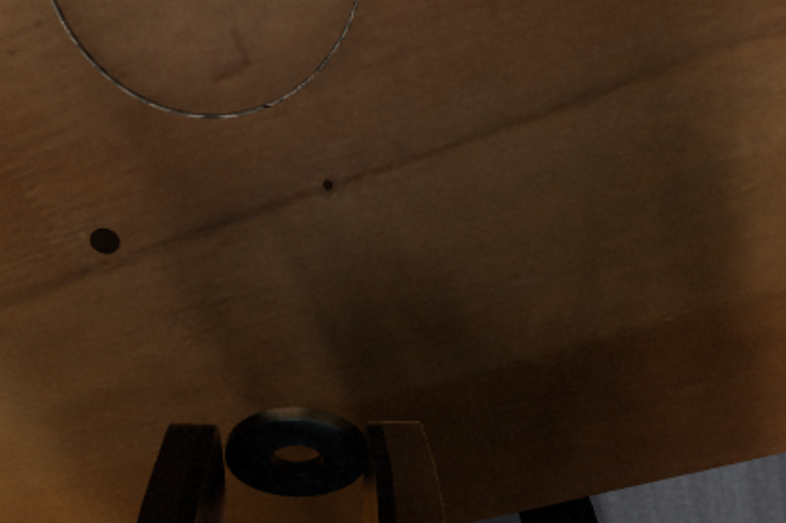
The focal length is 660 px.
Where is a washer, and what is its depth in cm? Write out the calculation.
Location: (246, 440)
Edge pixels: (225, 451), (364, 451)
Size in the image = 364 - 225 = 139 px
Actual size ~ 1.8 cm
Depth = focal length * actual size / size in the image = 660 * 1.8 / 139 = 8.5 cm
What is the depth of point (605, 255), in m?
0.191
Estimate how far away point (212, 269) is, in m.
0.200
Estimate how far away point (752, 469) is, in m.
1.339
